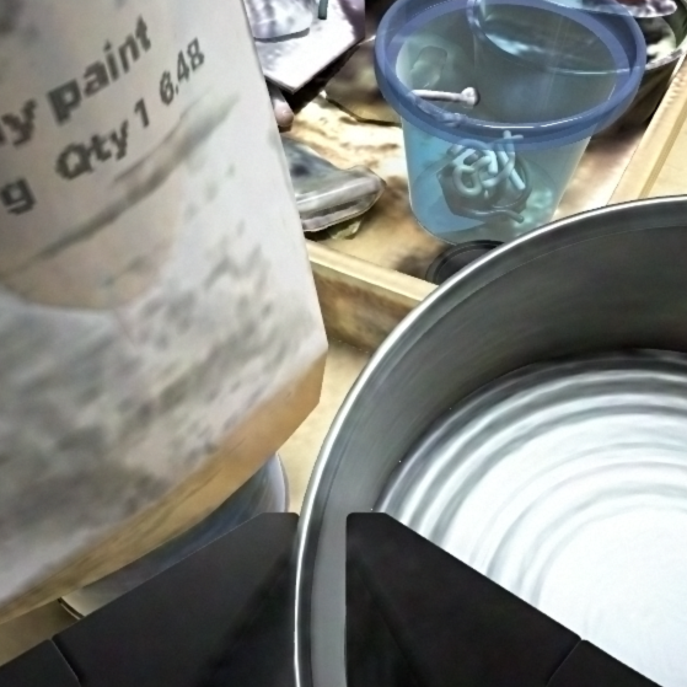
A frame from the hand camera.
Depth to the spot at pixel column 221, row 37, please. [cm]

9.9 centimeters.

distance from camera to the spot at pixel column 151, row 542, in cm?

13.9 centimeters.

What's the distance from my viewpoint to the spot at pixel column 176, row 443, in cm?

11.9 centimeters.

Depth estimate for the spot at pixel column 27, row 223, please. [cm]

8.1 centimeters.

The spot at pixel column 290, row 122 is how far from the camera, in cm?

29.1 centimeters.

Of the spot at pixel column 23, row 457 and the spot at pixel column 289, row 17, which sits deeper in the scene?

The spot at pixel column 289, row 17.

